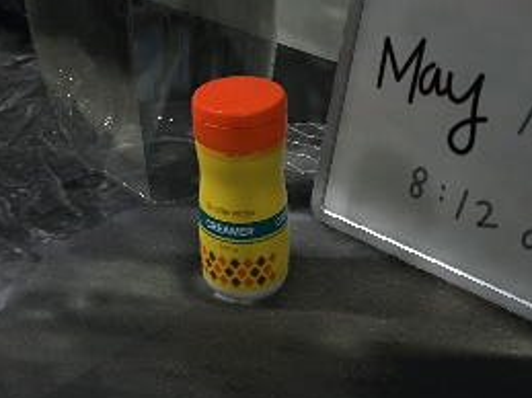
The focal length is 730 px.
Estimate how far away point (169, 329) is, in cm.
56.4
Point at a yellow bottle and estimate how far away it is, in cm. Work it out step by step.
Position in the image: (239, 210)
Edges: (199, 221), (289, 217)
Apparent size = √((289 − 199)² + (221 − 217)²) = 90 px
True size ≈ 7.0 cm
Distance = focal length × true size ÷ apparent size = 730 × 7.0 ÷ 90 = 56.8 cm
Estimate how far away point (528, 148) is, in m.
0.54
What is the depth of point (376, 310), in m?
0.57
